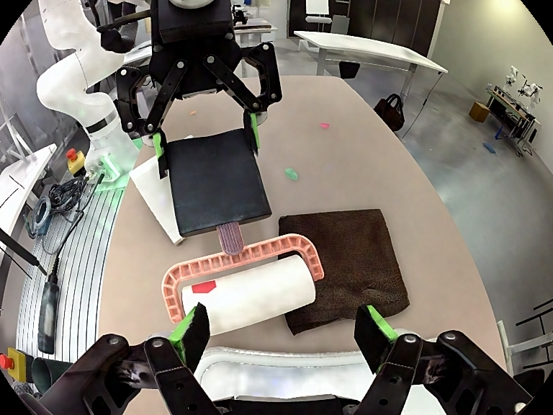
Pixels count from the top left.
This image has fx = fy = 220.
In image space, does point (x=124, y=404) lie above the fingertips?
No

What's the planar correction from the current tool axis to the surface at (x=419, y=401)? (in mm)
Right by 173 millimetres, down by 175 millimetres

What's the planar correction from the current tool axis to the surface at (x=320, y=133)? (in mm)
Right by 90 millimetres, up by 214 millimetres

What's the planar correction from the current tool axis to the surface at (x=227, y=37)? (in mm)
Left by 45 millimetres, up by 212 millimetres

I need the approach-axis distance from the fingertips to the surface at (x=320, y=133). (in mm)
Approximately 330 millimetres

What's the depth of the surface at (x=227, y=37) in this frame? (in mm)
Approximately 148 millimetres

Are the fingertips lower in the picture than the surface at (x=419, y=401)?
No

